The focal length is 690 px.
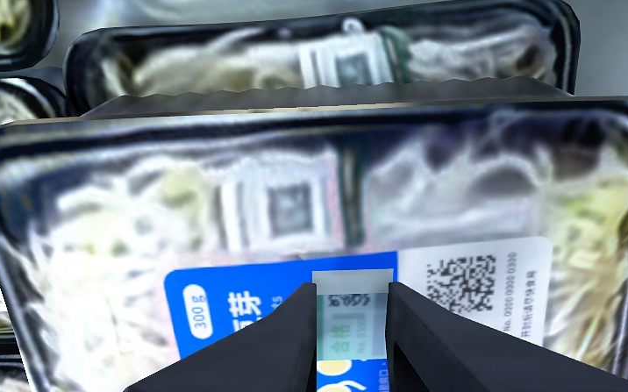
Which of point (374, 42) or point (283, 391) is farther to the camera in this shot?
point (374, 42)

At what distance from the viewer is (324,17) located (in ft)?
0.76

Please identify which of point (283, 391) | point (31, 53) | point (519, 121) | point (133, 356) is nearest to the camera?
point (283, 391)

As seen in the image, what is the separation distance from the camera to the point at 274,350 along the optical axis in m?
0.09

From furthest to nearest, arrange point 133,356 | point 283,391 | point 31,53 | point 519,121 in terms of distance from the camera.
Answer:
point 31,53
point 133,356
point 519,121
point 283,391

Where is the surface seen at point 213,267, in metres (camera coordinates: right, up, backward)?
(-0.026, -0.018, -0.176)

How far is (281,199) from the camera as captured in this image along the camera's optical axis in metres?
0.17

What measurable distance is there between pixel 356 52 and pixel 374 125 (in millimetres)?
73

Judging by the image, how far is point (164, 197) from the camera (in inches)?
6.71

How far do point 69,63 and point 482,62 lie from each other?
0.14 meters

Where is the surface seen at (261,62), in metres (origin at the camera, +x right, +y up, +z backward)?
(-0.018, 0.045, -0.233)

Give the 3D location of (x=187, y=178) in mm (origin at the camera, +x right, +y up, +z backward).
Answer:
(-31, 4, -169)

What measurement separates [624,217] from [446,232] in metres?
0.05

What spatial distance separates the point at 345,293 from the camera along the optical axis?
148 millimetres

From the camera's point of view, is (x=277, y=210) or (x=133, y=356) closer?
(x=277, y=210)

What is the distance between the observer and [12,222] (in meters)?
0.18

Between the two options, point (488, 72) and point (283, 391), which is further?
point (488, 72)

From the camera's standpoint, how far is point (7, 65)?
233mm

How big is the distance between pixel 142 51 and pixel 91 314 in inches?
3.90

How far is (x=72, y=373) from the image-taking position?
0.654 ft

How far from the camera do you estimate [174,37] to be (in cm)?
23.7

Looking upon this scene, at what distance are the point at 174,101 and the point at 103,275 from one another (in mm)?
62

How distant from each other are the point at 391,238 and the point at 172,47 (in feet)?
0.37
